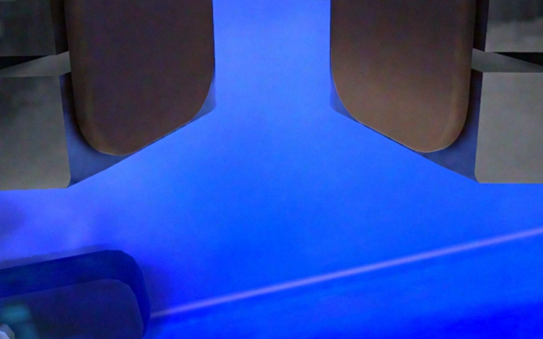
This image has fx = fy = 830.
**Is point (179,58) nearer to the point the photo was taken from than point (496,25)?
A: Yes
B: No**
B

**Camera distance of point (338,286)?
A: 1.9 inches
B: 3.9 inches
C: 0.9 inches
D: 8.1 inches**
D

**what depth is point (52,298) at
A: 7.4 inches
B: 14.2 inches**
A

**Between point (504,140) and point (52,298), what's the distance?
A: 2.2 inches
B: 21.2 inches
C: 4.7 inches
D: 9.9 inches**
C

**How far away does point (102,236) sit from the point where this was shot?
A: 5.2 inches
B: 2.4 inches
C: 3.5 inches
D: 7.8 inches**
D

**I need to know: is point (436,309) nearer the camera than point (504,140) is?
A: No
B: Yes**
A

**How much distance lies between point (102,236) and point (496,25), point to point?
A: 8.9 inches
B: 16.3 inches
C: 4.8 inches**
C

